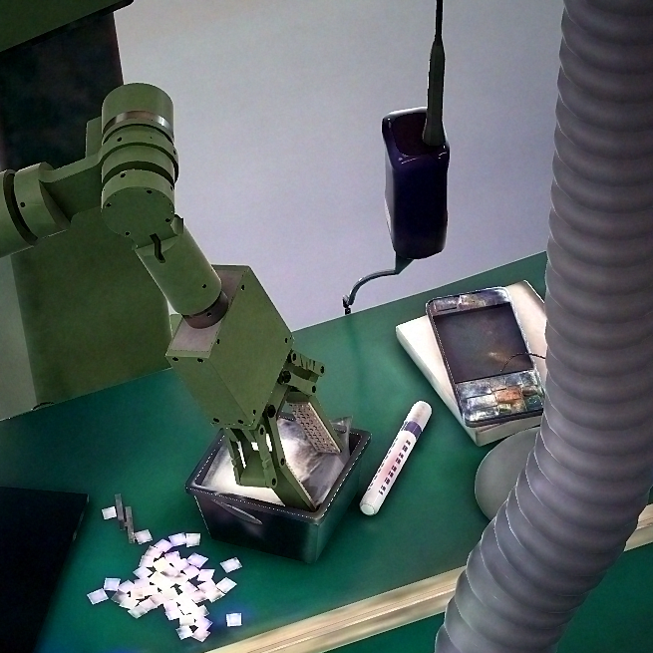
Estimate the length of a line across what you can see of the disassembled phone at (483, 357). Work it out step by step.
Actual size ≈ 7.8 cm
Opposite edges: (445, 370), (528, 343)
Size in the image = √((528 - 445)² + (370 - 343)²) = 87 px
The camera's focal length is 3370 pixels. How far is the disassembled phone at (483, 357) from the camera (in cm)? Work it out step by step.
Distance = focal length · actual size / size in the image = 3370 · 7.8 / 87 = 302.1 cm
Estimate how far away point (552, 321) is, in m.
2.17
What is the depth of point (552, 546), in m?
2.27
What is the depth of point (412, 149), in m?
2.54
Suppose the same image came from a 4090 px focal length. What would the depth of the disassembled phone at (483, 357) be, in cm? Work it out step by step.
Distance = focal length · actual size / size in the image = 4090 · 7.8 / 87 = 366.7 cm
